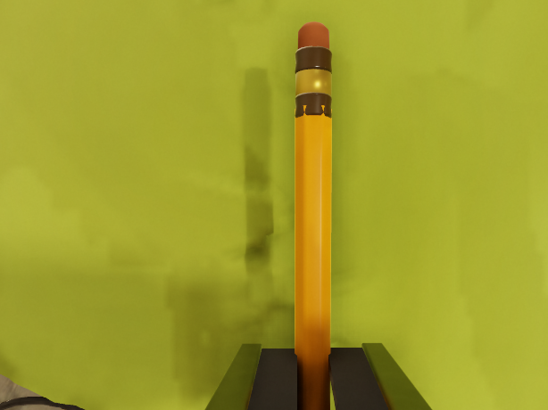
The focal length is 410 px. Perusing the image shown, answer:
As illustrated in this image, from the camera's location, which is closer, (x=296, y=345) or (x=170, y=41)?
(x=296, y=345)

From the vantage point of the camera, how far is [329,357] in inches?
3.12

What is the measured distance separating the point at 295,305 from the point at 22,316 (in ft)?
0.253

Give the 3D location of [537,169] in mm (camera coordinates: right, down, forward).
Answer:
(72, -10, 108)

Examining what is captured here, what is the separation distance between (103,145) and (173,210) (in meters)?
0.025

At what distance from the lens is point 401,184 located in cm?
11.0

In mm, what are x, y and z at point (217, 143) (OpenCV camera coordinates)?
(-15, -17, 113)

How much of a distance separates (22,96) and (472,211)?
12.2 centimetres

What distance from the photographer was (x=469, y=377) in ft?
0.354

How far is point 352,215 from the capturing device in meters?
0.111

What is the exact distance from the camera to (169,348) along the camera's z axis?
112mm

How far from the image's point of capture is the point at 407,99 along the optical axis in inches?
4.37

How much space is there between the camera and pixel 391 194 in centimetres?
11.0

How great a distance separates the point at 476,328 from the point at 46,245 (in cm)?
11.7

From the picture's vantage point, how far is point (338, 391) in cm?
6.5
